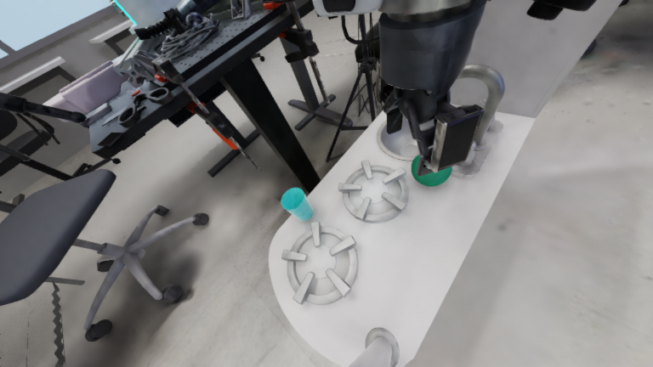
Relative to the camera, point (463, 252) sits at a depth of 0.29 m.
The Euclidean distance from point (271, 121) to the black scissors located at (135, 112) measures 0.29 m.
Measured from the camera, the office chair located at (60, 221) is 0.63 m away.
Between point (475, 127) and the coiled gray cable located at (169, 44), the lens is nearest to point (475, 127).
